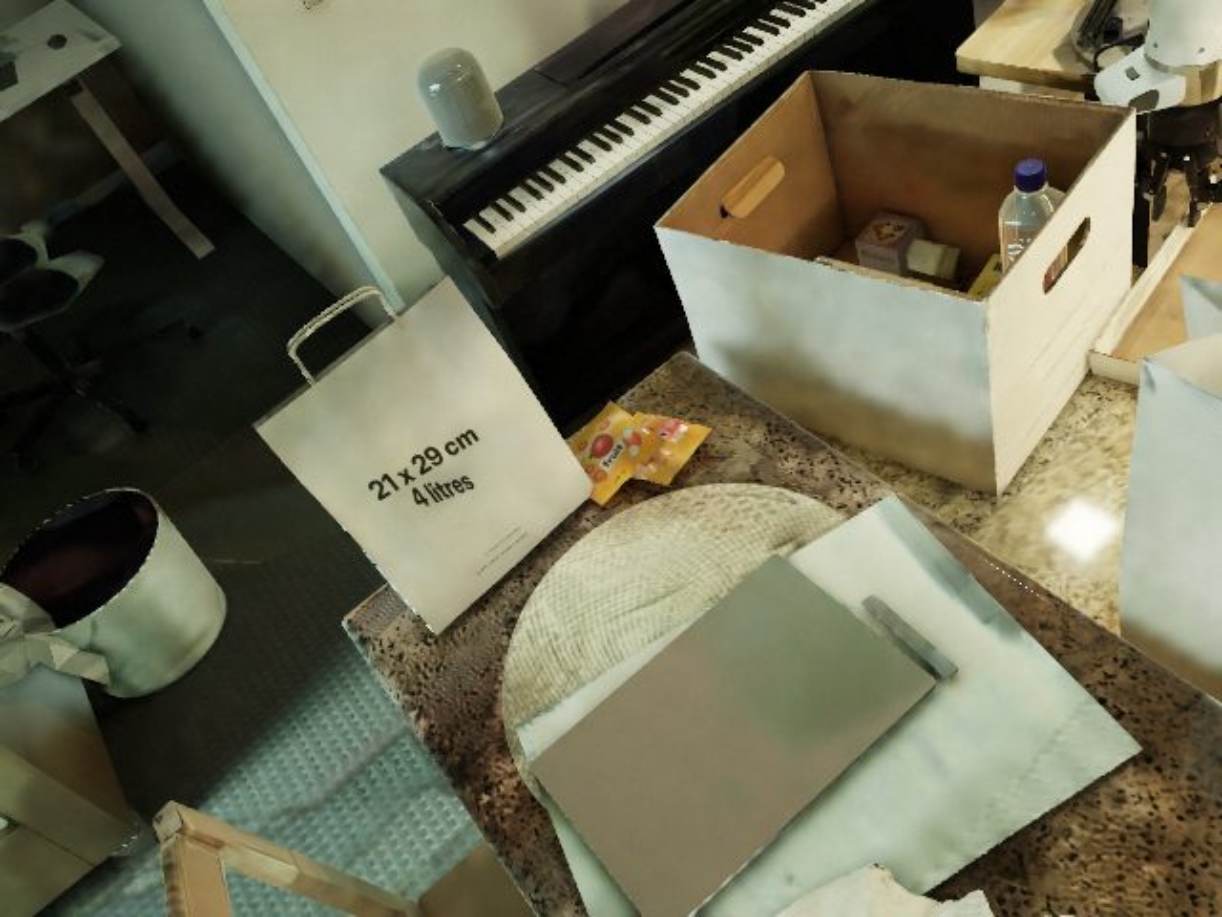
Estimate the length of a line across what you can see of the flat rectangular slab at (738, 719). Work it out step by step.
Real size ~ 29.7 cm
Edges: (596, 854), (853, 613)
Size in the image = sqrt((853 - 596)**2 + (854 - 613)**2) = 352 px
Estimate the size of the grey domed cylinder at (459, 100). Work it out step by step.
Real size ~ 18.7 cm
Edges: (435, 52), (482, 146)
Size in the image = sqrt((482 - 435)**2 + (146 - 52)**2) = 105 px
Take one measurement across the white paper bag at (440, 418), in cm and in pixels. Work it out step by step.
Real size ~ 21.9 cm
Edges: (332, 514), (509, 359)
Size in the image = sqrt((509 - 332)**2 + (514 - 359)**2) = 235 px
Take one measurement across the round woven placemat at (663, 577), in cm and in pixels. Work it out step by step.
Real size ~ 34.3 cm
Edges: (506, 729), (759, 485)
Size in the image = sqrt((759 - 506)**2 + (729 - 485)**2) = 351 px
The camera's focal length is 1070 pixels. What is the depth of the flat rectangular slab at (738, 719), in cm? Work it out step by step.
Distance from the camera = focal length * real size / size in the image = 1070 * 29.7 / 352 = 90.3 cm
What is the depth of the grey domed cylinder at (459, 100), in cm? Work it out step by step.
Distance from the camera = focal length * real size / size in the image = 1070 * 18.7 / 105 = 190.6 cm
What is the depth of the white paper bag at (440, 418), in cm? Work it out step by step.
Distance from the camera = focal length * real size / size in the image = 1070 * 21.9 / 235 = 99.7 cm
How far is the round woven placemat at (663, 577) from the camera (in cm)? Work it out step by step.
Distance from the camera = focal length * real size / size in the image = 1070 * 34.3 / 351 = 104.6 cm
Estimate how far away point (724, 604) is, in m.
0.982
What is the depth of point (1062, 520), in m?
1.082
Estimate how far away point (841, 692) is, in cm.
88.9
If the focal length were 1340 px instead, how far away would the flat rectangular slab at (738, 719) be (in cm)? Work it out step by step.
Distance from the camera = focal length * real size / size in the image = 1340 * 29.7 / 352 = 113.1 cm
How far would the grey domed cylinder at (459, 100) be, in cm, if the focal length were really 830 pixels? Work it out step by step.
Distance from the camera = focal length * real size / size in the image = 830 * 18.7 / 105 = 147.8 cm
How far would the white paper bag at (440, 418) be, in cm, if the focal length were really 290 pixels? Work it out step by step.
Distance from the camera = focal length * real size / size in the image = 290 * 21.9 / 235 = 27.0 cm
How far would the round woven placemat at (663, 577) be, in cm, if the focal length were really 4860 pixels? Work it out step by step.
Distance from the camera = focal length * real size / size in the image = 4860 * 34.3 / 351 = 474.9 cm
